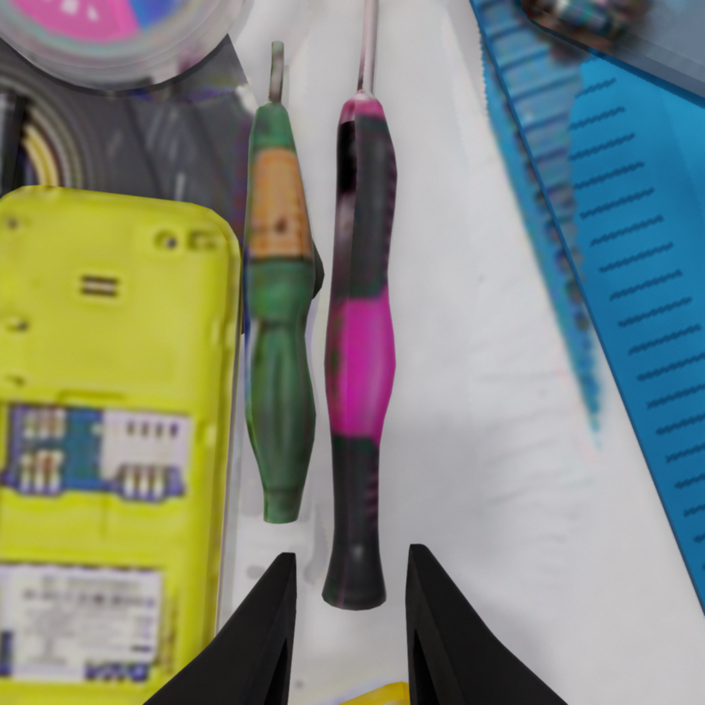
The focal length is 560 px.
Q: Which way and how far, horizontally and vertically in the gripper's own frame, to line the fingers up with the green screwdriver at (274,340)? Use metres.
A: Go 0.015 m to the left and 0.044 m up.
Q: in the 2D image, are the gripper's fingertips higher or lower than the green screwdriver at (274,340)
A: The gripper's fingertips are lower in the 2D image.
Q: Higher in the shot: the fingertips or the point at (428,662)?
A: In the shot, the fingertips appear higher than the point at (428,662).
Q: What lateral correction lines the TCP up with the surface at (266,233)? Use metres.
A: 0.016 m to the left, more or less.
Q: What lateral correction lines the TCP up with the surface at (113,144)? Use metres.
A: 0.050 m to the left, more or less.
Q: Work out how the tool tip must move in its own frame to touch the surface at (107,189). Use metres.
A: Using the gripper's own axes, the move from the fingertips to the surface at (107,189) is 0.052 m to the left, 0.069 m up and 0.036 m forward.
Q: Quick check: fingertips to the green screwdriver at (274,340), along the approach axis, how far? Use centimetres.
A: 1.3 cm along the approach axis.
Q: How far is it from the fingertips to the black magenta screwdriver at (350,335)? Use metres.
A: It's 0.047 m.
